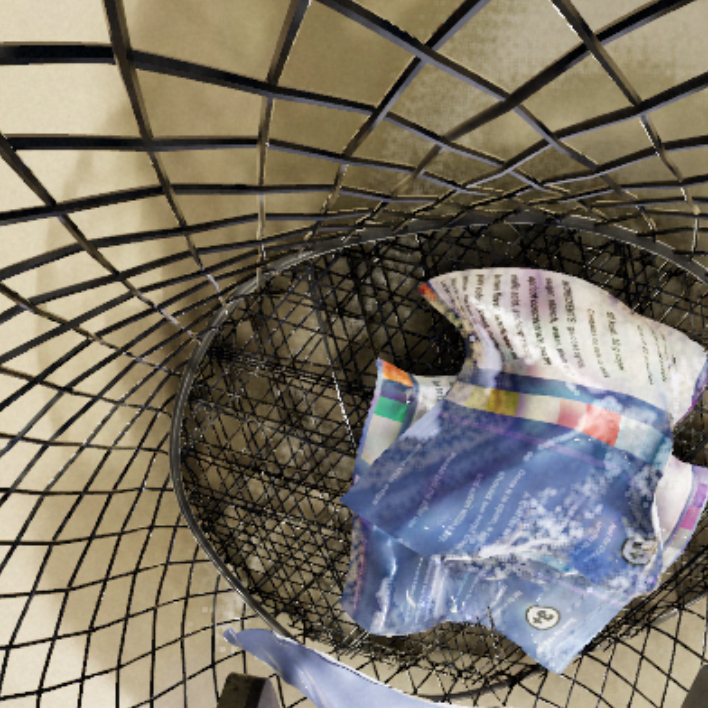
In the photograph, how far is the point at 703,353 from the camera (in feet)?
0.350

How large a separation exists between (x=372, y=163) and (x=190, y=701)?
189 millimetres

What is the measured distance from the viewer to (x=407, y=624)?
11.9 cm

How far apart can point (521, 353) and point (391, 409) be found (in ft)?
0.110

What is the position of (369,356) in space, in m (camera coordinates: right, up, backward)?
(0.003, -0.001, -0.123)

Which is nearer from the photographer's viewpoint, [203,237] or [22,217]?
[22,217]

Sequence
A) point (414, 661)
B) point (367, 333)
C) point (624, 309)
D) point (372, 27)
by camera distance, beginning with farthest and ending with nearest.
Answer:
point (414, 661)
point (367, 333)
point (624, 309)
point (372, 27)

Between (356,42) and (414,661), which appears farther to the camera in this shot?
(414,661)

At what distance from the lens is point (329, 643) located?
149 millimetres

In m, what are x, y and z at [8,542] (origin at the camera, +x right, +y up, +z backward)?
(-0.061, -0.031, -0.083)

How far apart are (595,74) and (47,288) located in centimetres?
13.7

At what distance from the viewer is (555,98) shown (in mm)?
101

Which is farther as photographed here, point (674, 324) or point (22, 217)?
point (674, 324)

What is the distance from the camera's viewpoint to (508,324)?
0.291ft

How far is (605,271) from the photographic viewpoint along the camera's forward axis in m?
0.107

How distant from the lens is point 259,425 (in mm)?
129

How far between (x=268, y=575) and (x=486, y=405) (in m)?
0.082

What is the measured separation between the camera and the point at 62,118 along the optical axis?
0.395 feet

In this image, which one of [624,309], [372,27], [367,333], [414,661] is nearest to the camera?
[372,27]

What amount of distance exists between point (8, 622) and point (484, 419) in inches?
7.97

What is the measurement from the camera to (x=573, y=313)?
0.092m

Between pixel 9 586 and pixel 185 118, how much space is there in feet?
0.554

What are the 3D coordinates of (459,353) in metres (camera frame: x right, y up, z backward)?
(0.022, 0.000, -0.119)
